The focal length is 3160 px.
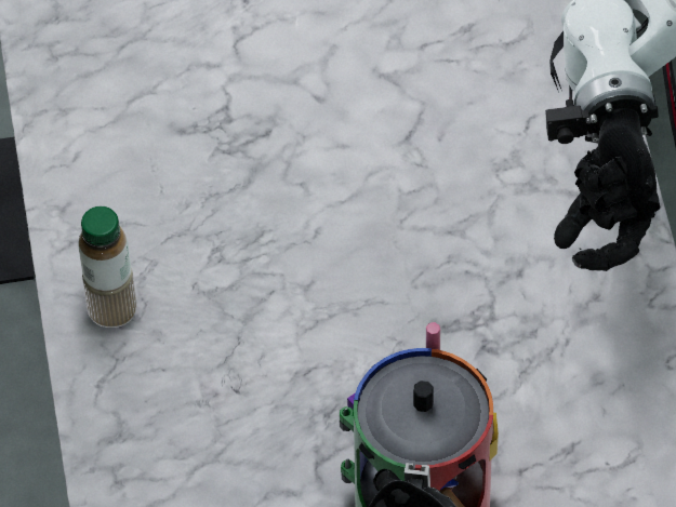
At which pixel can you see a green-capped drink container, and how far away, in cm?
[115,295], 337.0 cm

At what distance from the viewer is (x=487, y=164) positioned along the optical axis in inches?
139.23

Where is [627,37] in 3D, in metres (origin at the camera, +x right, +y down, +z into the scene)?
(0.299, -0.223, 3.254)

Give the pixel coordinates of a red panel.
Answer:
(436, 476)

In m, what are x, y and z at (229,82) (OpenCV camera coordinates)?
(-0.123, -0.195, 3.607)

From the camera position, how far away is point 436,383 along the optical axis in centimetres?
315.4

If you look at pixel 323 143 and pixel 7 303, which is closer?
pixel 323 143

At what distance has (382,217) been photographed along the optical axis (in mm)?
3499

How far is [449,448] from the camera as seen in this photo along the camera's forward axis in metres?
3.122

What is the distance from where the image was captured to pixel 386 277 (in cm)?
345.5

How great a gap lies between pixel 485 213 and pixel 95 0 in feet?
1.772

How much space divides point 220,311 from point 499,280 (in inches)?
12.06

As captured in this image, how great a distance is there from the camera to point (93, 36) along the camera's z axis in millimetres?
3648

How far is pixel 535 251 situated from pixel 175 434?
0.451 m

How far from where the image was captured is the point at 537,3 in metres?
3.662

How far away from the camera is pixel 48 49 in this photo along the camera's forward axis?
363.9 centimetres

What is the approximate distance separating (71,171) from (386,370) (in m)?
0.545
